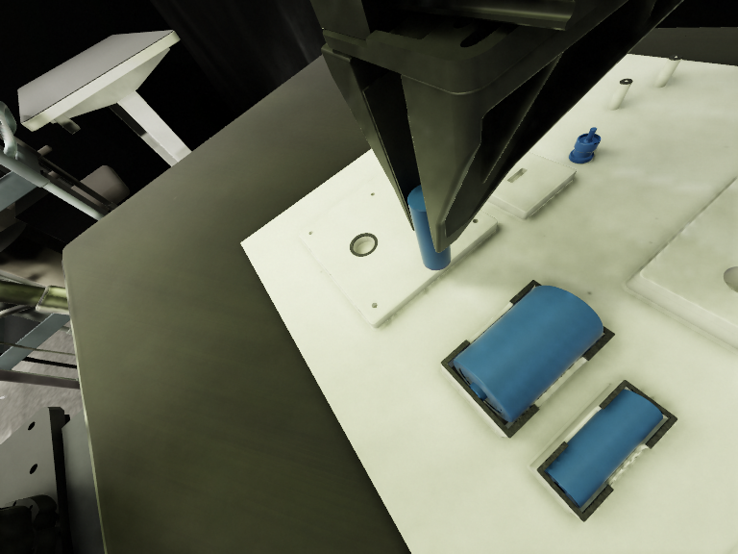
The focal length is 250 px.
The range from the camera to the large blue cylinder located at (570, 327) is 0.107 metres.
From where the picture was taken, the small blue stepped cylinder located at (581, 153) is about 0.181 metres away.
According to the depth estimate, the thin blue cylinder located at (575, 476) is 0.097 metres from the camera.
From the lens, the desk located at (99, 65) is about 1.021 metres away.
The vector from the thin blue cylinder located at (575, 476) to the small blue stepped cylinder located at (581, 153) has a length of 0.198 metres.
